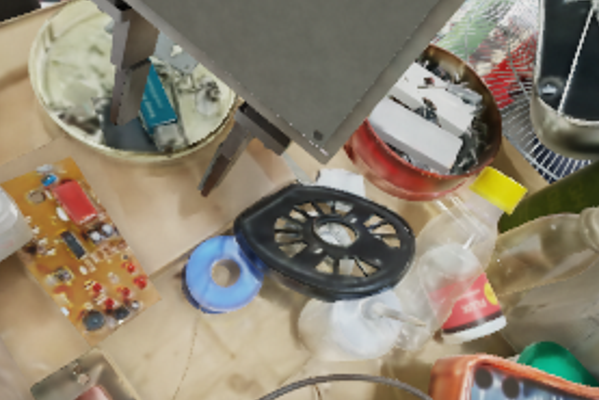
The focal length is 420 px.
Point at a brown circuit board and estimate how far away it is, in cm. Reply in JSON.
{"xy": [85, 295], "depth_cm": 26.3}
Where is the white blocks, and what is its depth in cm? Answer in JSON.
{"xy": [455, 115], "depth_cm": 39.6}
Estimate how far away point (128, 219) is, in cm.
29.1
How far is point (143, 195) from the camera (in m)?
0.298
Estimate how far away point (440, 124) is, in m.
0.398
